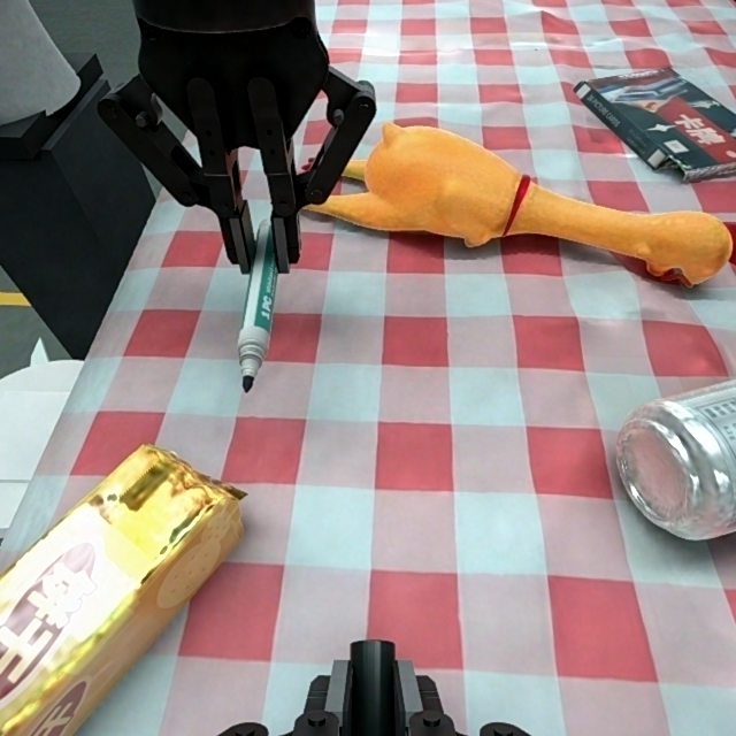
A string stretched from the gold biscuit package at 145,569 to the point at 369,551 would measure 10.0 cm.
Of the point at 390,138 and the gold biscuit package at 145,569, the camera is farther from the point at 390,138.
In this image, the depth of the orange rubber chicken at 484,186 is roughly 34.6 cm.
